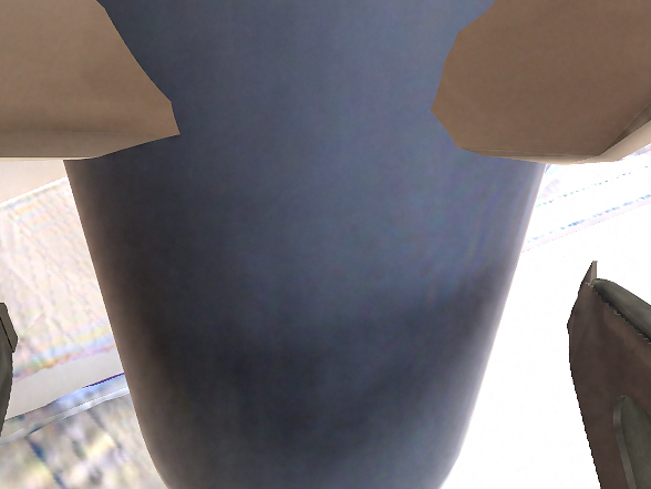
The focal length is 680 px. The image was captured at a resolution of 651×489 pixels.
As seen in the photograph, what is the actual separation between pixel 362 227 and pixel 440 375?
47 millimetres

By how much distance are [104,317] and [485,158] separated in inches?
11.85

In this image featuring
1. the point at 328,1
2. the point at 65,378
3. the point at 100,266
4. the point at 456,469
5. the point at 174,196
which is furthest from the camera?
the point at 65,378

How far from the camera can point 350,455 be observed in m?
0.136

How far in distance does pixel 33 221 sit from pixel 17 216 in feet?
0.040

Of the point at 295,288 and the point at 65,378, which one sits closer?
the point at 295,288

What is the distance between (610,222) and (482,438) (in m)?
0.203

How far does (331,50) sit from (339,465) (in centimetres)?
9.0

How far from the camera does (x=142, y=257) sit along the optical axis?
0.109 metres

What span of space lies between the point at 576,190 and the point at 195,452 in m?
0.401

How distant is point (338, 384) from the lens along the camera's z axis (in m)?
0.119

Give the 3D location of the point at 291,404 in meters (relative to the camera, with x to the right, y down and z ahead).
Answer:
(-0.006, 0.029, 0.123)

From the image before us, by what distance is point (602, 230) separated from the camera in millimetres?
438

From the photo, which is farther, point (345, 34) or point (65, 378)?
point (65, 378)

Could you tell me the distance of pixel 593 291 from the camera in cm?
10.5

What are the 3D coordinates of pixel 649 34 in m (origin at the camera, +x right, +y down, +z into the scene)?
(0.008, -0.005, 0.017)

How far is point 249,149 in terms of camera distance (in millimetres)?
87

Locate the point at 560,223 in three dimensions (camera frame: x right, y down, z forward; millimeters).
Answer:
(155, -14, 452)

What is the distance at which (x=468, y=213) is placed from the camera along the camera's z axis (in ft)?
0.337

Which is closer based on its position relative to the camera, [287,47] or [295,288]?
[287,47]

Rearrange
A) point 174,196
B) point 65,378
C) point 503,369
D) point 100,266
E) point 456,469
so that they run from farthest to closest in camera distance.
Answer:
point 503,369
point 65,378
point 456,469
point 100,266
point 174,196

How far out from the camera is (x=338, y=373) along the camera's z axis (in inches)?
4.62

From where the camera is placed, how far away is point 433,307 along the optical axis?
11.4 cm
